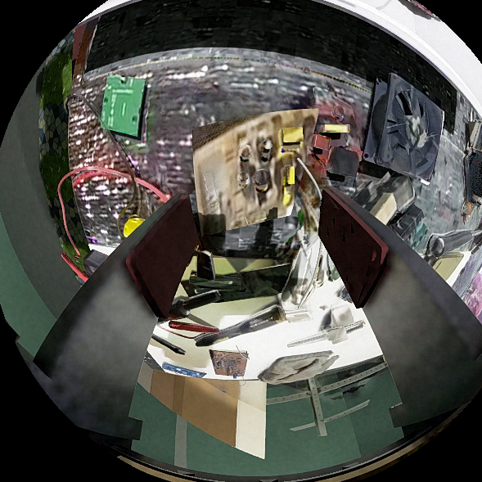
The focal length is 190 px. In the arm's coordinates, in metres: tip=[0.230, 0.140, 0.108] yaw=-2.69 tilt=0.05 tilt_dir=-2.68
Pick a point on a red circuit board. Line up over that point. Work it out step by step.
Red circuit board: pixel (337, 154)
Going straight down, the gripper lands at: (250, 177)
Offset right in the picture ≈ 0.065 m
Offset up in the picture ≈ 0.019 m
Picture right, in the arm's axes = (cos(yaw), sin(yaw)) = (cos(-2.69), sin(-2.69)) = (-0.900, -0.436)
Picture up, in the arm's axes = (-sin(yaw), cos(yaw)) = (0.436, -0.900)
Move = offset right * picture right + offset up * picture up = 0.065 * (-0.900, -0.436) + 0.019 * (0.436, -0.900) = (-0.050, -0.045) m
Goal = tip + move = (0.230, 0.140) + (-0.050, -0.045) = (0.180, 0.095) m
Distance to move = sqrt((-0.050)^2 + (-0.045)^2) = 0.067 m
Lined up before moving (within 0.02 m)? 0.067 >= 0.02, so no
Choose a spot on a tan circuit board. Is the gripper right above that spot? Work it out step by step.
Tan circuit board: pixel (266, 145)
Going straight down, the gripper lands at: (250, 177)
Offset right in the picture ≈ 0.011 m
Offset up in the picture ≈ 0.023 m
Picture right, in the arm's axes = (cos(yaw), sin(yaw)) = (cos(-2.69), sin(-2.69)) = (-0.900, -0.436)
Picture up, in the arm's axes = (-sin(yaw), cos(yaw)) = (0.436, -0.900)
Move = offset right * picture right + offset up * picture up = 0.011 * (-0.900, -0.436) + 0.023 * (0.436, -0.900) = (0.000, -0.025) m
Goal = tip + move = (0.230, 0.140) + (0.000, -0.025) = (0.230, 0.115) m
Distance to move = sqrt(0.000^2 + (-0.025)^2) = 0.025 m
Lined up (within 0.02 m)? 0.025 >= 0.02, so no
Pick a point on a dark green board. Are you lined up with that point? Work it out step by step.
Dark green board: pixel (261, 285)
Going straight down, the gripper lands at: (250, 177)
Offset right in the picture ≈ 0.005 m
Offset up in the picture ≈ -0.111 m
Picture right, in the arm's axes = (cos(yaw), sin(yaw)) = (cos(-2.69), sin(-2.69)) = (-0.900, -0.436)
Picture up, in the arm's axes = (-sin(yaw), cos(yaw)) = (0.436, -0.900)
Move = offset right * picture right + offset up * picture up = 0.005 * (-0.900, -0.436) + (-0.111) * (0.436, -0.900) = (-0.053, 0.098) m
Goal = tip + move = (0.230, 0.140) + (-0.053, 0.098) = (0.177, 0.238) m
Distance to move = sqrt((-0.053)^2 + 0.098^2) = 0.111 m
Lined up (within 0.02 m)? 0.111 >= 0.02, so no
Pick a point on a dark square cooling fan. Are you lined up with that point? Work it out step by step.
Dark square cooling fan: pixel (409, 142)
Going straight down, the gripper lands at: (250, 177)
Offset right in the picture ≈ 0.133 m
Offset up in the picture ≈ 0.036 m
Picture right, in the arm's axes = (cos(yaw), sin(yaw)) = (cos(-2.69), sin(-2.69)) = (-0.900, -0.436)
Picture up, in the arm's axes = (-sin(yaw), cos(yaw)) = (0.436, -0.900)
Move = offset right * picture right + offset up * picture up = 0.133 * (-0.900, -0.436) + 0.036 * (0.436, -0.900) = (-0.104, -0.090) m
Goal = tip + move = (0.230, 0.140) + (-0.104, -0.090) = (0.126, 0.050) m
Distance to move = sqrt((-0.104)^2 + (-0.090)^2) = 0.138 m
Lined up (within 0.02 m)? 0.138 >= 0.02, so no
